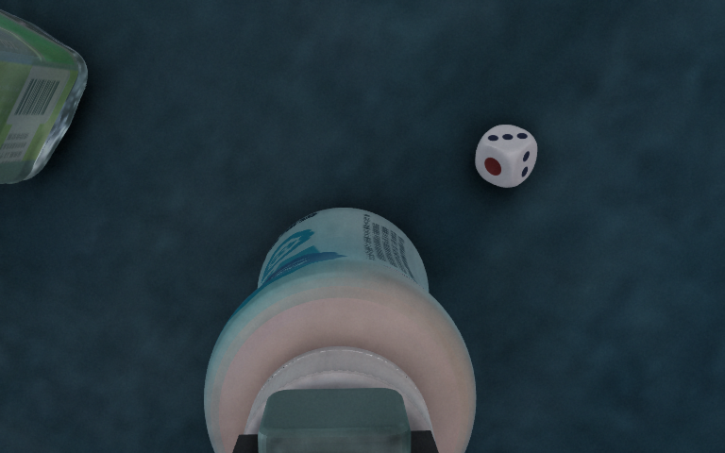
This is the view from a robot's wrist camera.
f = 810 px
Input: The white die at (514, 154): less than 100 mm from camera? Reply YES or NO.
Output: NO.
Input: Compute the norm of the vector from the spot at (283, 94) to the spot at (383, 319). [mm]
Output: 155 mm.
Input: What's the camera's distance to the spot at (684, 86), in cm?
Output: 31.7 cm.
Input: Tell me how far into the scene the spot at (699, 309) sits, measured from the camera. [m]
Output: 0.329 m.
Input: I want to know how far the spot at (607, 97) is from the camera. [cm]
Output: 31.7 cm.
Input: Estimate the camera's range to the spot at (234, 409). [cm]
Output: 18.4 cm.
